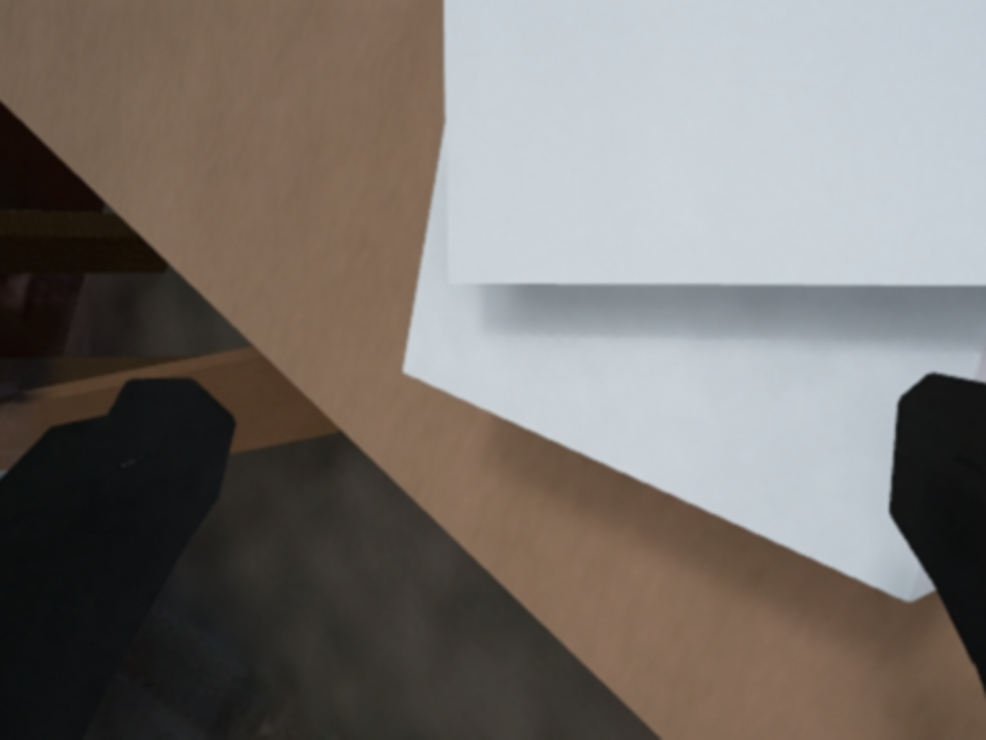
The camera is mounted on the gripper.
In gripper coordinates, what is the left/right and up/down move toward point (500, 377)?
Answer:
left 0.7 centimetres, down 3.3 centimetres
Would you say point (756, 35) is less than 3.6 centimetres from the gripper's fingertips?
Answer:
no
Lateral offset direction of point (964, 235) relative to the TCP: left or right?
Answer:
right
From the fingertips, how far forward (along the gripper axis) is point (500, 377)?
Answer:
9.1 centimetres
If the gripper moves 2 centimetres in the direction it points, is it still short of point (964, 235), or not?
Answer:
yes
